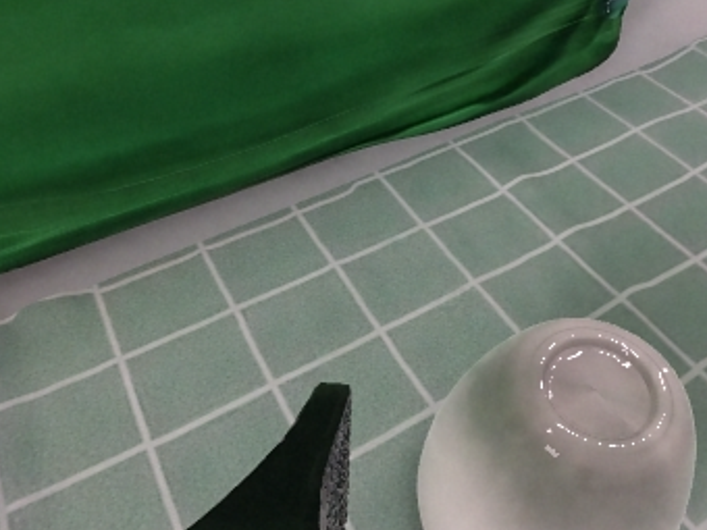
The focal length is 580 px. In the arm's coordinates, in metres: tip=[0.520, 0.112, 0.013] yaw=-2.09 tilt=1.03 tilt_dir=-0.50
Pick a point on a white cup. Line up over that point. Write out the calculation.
White cup: at (533, 501)
Where the gripper would land: (569, 453)
Offset right in the image ≈ -0.006 m
Offset up in the image ≈ -0.006 m
Image right, in the arm's axes = (cos(yaw), sin(yaw)) = (cos(-2.09), sin(-2.09)) = (-0.496, -0.868)
Image up, in the arm's axes = (-sin(yaw), cos(yaw)) = (0.868, -0.496)
Move = offset right * image right + offset up * image up = -0.006 * (-0.496, -0.868) + (-0.006) * (0.868, -0.496) = (-0.002, 0.008) m
Target = tip + move = (0.520, 0.112) + (-0.002, 0.008) = (0.518, 0.120) m
Distance to move = sqrt((-0.002)^2 + 0.008^2) = 0.008 m
Lined up already (within 0.02 m)? 0.008 < 0.02, so yes
